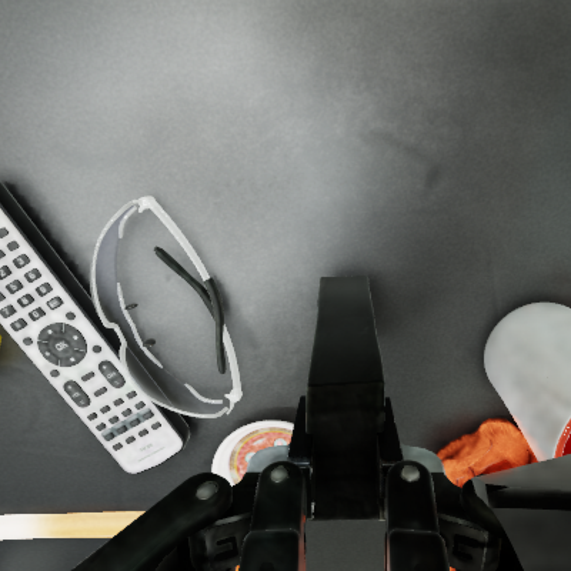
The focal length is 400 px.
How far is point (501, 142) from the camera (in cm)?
24.3
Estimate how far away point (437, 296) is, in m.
0.27
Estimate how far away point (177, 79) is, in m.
0.23
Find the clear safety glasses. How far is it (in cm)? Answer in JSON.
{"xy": [184, 394], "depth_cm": 27.2}
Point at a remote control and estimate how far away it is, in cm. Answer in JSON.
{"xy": [56, 307], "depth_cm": 24.1}
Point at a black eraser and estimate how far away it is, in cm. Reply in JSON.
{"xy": [344, 408], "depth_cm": 12.6}
